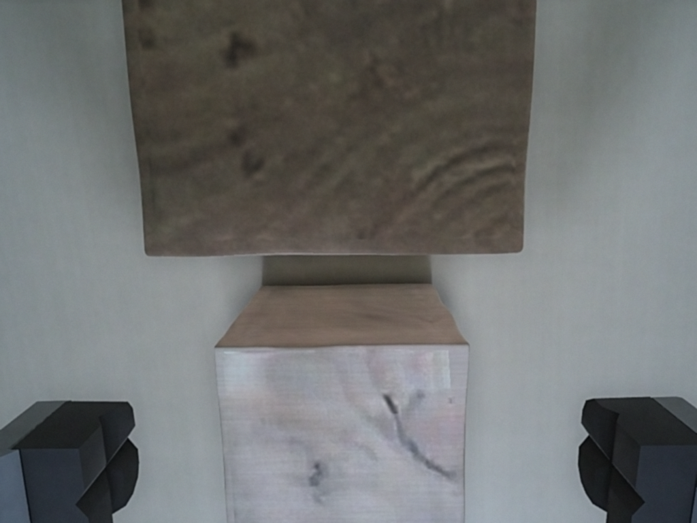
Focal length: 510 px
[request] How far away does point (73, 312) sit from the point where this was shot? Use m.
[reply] 0.121 m from the camera.
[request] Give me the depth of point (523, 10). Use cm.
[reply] I'd say 6.0 cm.
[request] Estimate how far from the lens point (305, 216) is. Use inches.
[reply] Around 2.6 in.
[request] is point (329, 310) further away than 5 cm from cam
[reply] Yep
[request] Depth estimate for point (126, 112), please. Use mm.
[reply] Somewhere near 112 mm.
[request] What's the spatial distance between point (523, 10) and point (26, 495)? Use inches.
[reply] Approximately 3.6 in.
